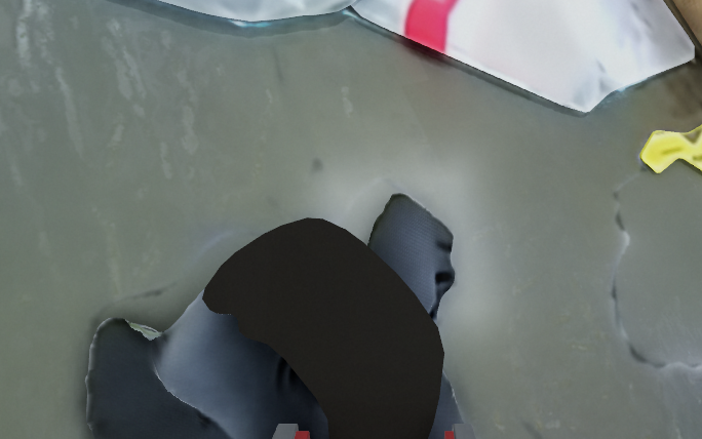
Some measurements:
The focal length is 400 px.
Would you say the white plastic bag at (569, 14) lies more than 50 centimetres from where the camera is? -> No.
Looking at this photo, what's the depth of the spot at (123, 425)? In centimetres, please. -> 14.5 centimetres.
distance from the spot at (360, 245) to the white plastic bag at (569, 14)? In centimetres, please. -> 24.7 centimetres.
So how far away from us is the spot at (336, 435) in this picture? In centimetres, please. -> 10.1 centimetres.
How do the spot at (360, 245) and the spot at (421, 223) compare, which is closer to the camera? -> The spot at (360, 245).
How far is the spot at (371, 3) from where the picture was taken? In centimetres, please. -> 24.6 centimetres.
